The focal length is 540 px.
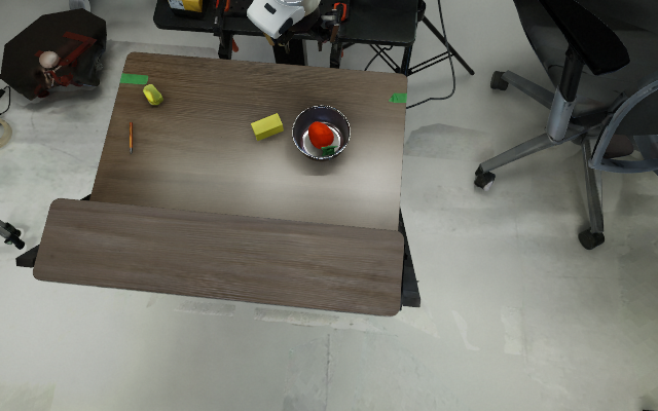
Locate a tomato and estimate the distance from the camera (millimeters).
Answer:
(316, 134), 1095 millimeters

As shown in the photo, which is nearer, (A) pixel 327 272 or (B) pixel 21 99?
(A) pixel 327 272

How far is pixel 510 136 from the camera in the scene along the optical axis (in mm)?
1908

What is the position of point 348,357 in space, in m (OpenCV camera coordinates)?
(0.059, 0.470, 1.677)

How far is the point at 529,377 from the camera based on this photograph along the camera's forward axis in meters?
1.653

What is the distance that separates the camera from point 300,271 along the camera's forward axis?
3.015 feet

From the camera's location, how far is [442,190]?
1846 mm

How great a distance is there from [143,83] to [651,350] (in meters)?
1.649

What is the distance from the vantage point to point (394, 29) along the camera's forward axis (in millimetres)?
1218

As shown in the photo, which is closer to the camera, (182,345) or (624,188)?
(182,345)

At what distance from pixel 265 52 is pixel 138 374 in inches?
47.29

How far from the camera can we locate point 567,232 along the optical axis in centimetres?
179.5

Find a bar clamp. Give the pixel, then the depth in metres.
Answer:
[217, 25], 1.175 metres

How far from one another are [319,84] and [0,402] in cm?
138.4

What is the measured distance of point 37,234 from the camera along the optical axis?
1812 millimetres

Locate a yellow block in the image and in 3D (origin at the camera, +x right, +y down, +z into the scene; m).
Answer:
(263, 131), at (-0.134, -0.153, 1.114)

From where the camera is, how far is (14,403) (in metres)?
1.645

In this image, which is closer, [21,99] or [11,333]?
[11,333]

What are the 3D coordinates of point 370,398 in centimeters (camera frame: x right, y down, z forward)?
(12.6, 58.3, 163.9)

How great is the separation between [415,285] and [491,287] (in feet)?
2.890
